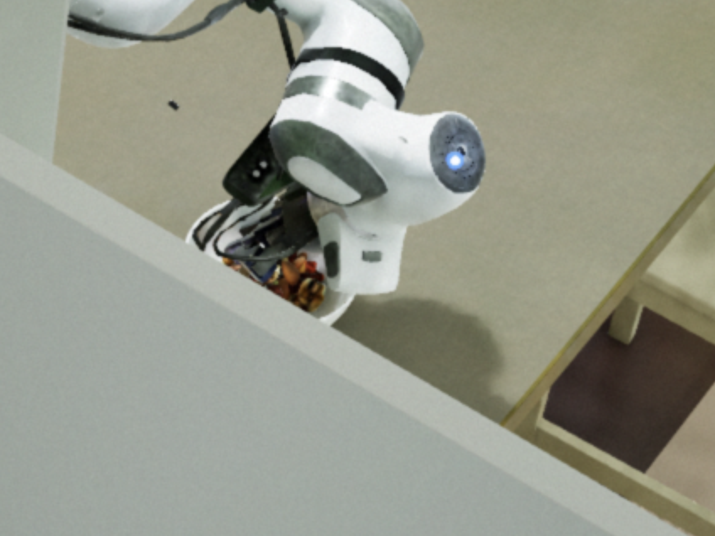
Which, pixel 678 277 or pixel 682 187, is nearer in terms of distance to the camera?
pixel 682 187

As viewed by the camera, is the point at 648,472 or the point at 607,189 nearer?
the point at 607,189

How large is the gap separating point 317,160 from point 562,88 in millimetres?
616

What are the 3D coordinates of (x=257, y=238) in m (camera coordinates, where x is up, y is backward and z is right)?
(0.027, -3.086, -0.093)

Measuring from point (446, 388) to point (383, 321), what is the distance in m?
0.096

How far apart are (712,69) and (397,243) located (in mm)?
602

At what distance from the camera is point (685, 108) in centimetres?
340.9

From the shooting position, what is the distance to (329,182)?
9.590ft

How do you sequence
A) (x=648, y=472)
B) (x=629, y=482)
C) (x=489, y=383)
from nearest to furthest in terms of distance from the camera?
(x=489, y=383) < (x=629, y=482) < (x=648, y=472)

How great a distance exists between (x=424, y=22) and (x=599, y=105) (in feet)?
0.664

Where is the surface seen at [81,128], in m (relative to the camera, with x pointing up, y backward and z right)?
(0.136, -3.274, -0.270)

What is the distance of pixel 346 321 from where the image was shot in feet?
10.361

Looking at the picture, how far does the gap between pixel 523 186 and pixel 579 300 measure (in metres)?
0.152

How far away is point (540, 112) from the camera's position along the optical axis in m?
3.377

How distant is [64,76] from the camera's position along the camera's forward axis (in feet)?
10.885

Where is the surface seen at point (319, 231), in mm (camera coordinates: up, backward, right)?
(32, -2972, -34)

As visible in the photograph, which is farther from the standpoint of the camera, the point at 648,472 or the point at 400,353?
the point at 648,472

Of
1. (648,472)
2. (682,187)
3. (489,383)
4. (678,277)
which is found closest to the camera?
(489,383)

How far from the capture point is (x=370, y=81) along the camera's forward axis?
2.863m

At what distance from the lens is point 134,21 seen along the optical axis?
277.1 cm

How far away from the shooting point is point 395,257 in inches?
117.45

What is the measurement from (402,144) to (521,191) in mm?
472

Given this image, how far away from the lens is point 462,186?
2862mm
